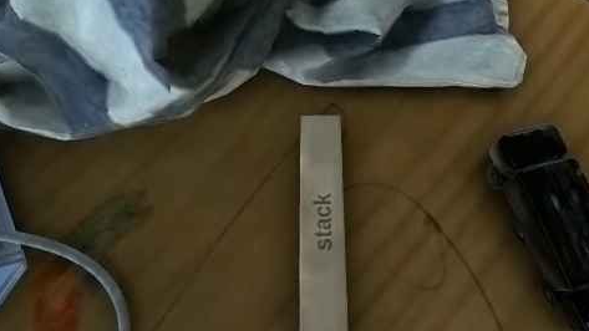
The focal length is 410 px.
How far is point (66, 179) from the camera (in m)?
0.162
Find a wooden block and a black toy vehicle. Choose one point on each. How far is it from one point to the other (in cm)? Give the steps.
Wooden block: at (320, 162), depth ≈ 13.9 cm
Black toy vehicle: at (580, 276), depth ≈ 13.1 cm
Difference in the image plane ≈ 8.9 cm
Depth difference = 13.9 − 13.1 = 0.8 cm
Total distance = √(difference in the image plane² + depth difference²) = √(8.9² + 0.8²) = 8.9 cm
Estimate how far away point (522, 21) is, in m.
0.191
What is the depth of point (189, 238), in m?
0.153
